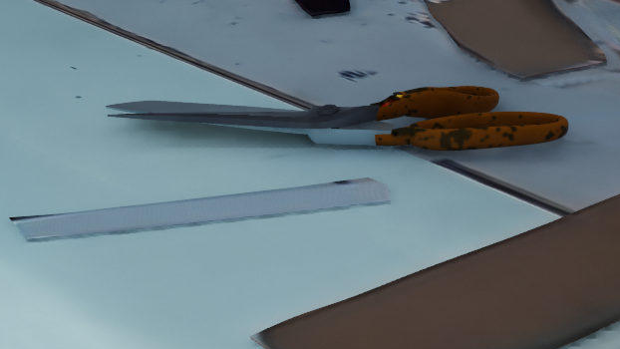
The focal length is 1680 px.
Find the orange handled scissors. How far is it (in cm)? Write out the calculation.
Pixel: (456, 109)
Edge pixels: (128, 118), (565, 118)
Apparent size = 565 - 128 = 437 px
True size ≈ 27.3 cm
Depth = focal length * true size / apparent size = 1680 * 27.3 / 437 = 105.0 cm
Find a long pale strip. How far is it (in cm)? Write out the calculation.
Pixel: (197, 206)
Edge pixels: (18, 230), (388, 188)
Apparent size = sqrt((388 - 18)^2 + (230 - 188)^2) = 372 px
True size ≈ 21.5 cm
Depth = focal length * true size / apparent size = 1680 * 21.5 / 372 = 97.1 cm
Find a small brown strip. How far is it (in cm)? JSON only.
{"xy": [435, 321], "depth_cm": 87.1}
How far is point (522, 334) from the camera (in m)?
0.861
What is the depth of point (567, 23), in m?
1.236
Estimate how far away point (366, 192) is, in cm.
99.7
